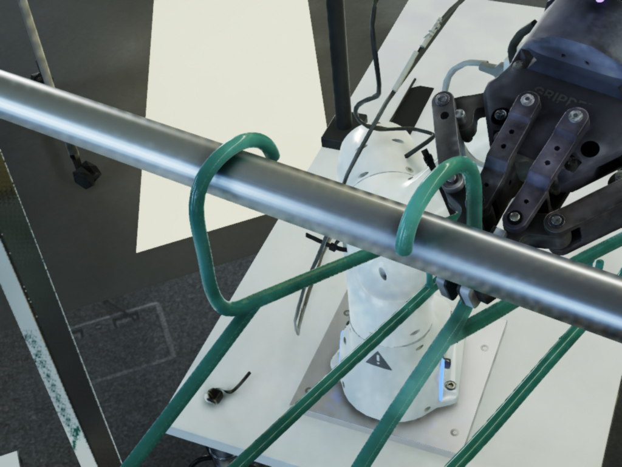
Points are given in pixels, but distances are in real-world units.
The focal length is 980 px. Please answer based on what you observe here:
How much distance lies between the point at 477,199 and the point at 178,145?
147 mm

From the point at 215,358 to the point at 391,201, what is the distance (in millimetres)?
151

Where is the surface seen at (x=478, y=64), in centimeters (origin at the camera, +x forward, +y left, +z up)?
(62.3, -10.6, 10.7)

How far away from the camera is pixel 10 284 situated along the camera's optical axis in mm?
671

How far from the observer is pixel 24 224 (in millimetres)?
648

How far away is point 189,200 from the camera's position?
1.520 ft

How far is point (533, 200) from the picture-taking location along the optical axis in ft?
1.525

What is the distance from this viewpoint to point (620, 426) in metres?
2.210

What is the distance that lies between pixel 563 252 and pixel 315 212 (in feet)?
0.404

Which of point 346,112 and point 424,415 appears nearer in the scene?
point 424,415

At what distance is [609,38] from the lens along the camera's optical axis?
1.533 ft

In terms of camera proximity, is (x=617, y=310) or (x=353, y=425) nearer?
(x=617, y=310)

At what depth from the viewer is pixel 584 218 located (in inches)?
17.85

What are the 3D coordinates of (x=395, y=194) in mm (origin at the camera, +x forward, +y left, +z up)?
(1083, -93, 43)

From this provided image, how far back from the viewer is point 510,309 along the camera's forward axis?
1.710 feet

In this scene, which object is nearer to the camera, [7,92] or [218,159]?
[218,159]

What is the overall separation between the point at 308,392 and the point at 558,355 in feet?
0.522
